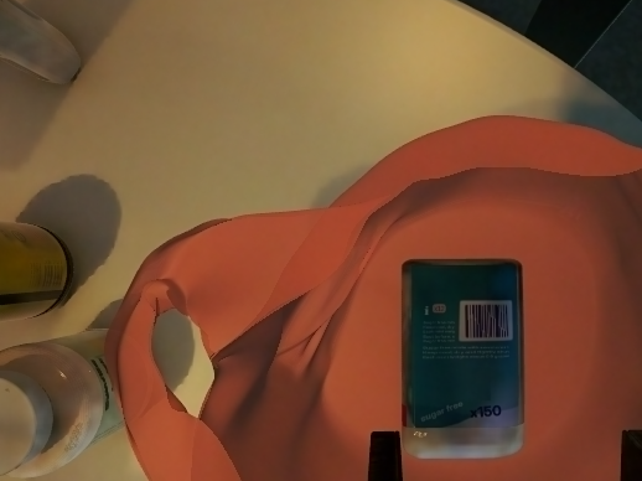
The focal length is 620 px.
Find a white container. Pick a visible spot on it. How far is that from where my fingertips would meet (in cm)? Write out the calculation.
Where the fingertips would meet: at (505, 461), depth ≈ 16.1 cm
White container: at (32, 45), depth ≈ 29.4 cm
Ahead = object depth − fingertip depth = 29.4 − 16.1 = 13.3 cm
Right of the fingertips ≈ -20.1 cm
Down from the fingertips ≈ -14.8 cm
Distance = √(ahead² + right² + down²) = √(13.3² + (-20.1)² + (-14.8)²) = 28.3 cm
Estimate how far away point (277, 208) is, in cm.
33.4
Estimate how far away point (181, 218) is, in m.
0.334
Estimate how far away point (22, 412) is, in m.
0.234
